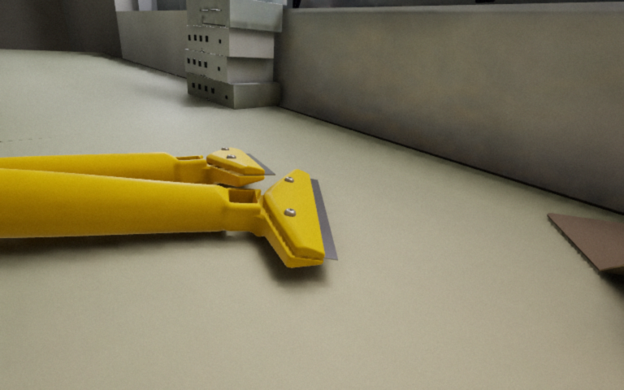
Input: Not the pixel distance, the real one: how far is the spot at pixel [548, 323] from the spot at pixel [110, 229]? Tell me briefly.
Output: Around 19.6 centimetres.
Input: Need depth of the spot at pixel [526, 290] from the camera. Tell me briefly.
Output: The spot at pixel [526, 290] sits about 16.0 centimetres away.
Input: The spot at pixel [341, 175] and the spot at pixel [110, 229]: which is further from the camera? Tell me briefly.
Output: It's the spot at pixel [341, 175].
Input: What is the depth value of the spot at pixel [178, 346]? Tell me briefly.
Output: I'd say 11.8 centimetres.
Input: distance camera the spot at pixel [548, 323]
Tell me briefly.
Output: 14.1 centimetres or so.
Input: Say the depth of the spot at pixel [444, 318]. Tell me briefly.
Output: Its depth is about 13.9 centimetres.
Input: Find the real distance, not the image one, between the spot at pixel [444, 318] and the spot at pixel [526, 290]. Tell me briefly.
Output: 5.1 centimetres or so.
